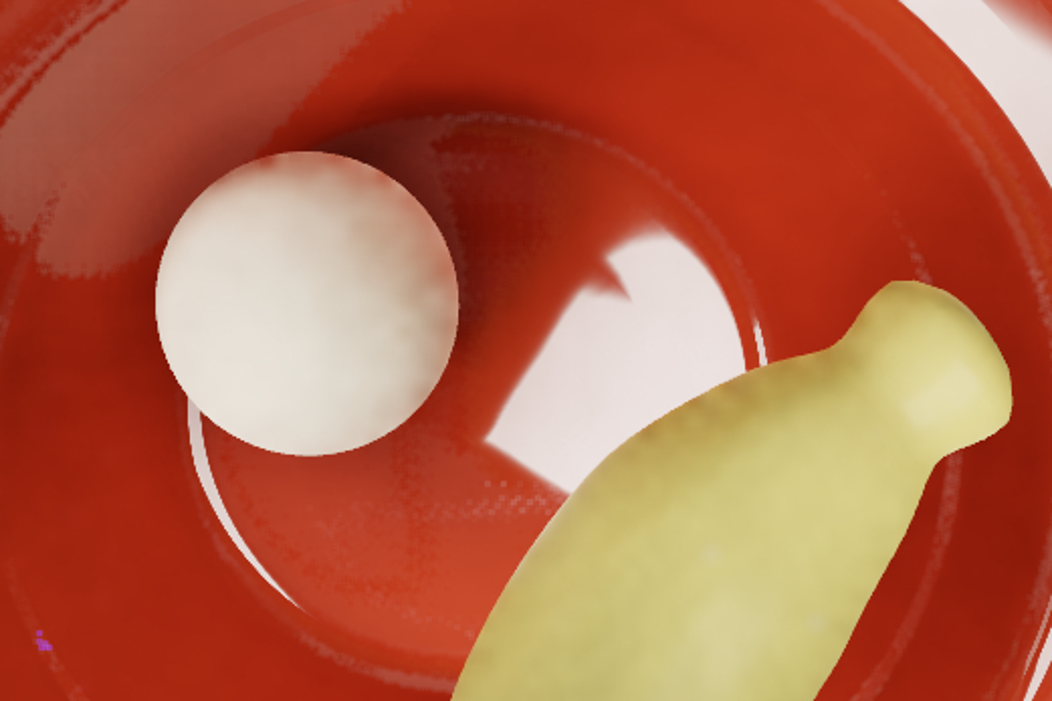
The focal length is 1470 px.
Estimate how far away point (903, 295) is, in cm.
12.6
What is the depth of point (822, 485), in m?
0.121
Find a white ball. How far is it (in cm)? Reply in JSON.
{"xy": [293, 269], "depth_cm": 17.4}
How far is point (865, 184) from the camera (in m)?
0.177
